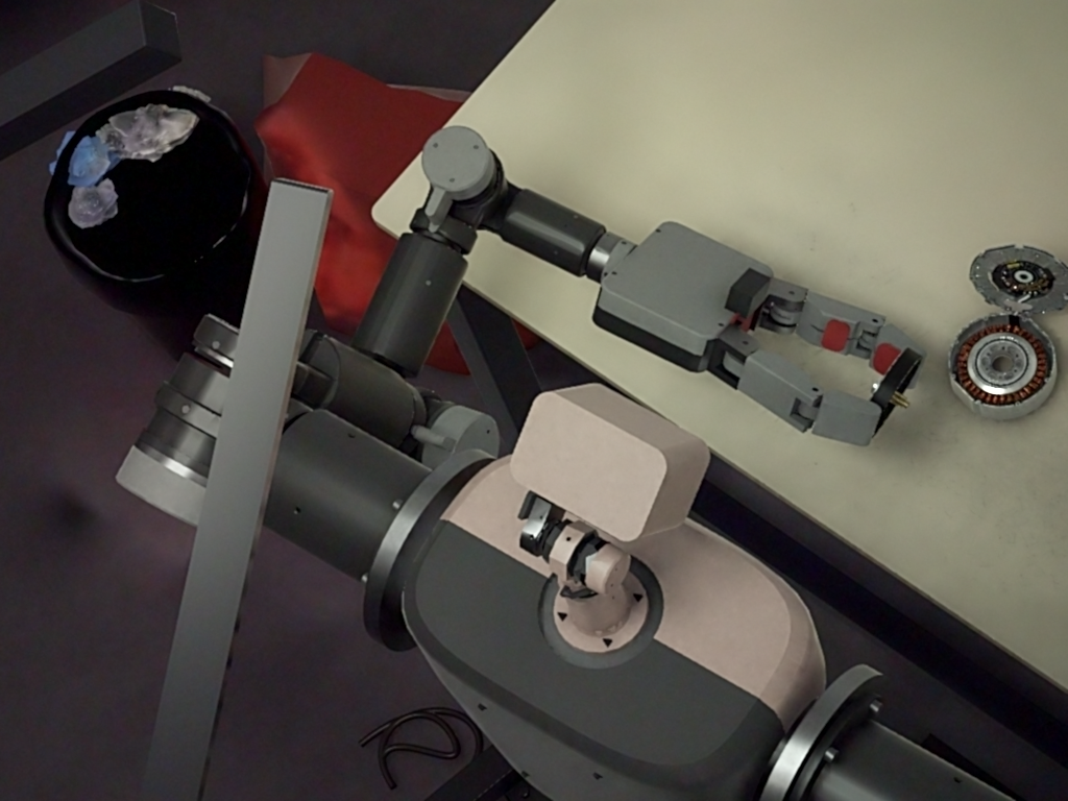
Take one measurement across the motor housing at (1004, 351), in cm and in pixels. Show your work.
Physical size ≈ 15.7 cm
Opposite edges: (994, 419), (1020, 247)
Size in the image = √((1020 - 994)² + (419 - 247)²) = 174 px
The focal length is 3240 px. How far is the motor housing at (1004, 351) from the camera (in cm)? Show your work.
Depth = focal length · physical size / size in the image = 3240 · 15.7 / 174 = 292.3 cm
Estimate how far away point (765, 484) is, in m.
2.91
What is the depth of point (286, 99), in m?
3.75
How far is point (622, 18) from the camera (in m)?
3.15
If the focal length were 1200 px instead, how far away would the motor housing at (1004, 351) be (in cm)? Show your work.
Depth = focal length · physical size / size in the image = 1200 · 15.7 / 174 = 108.3 cm
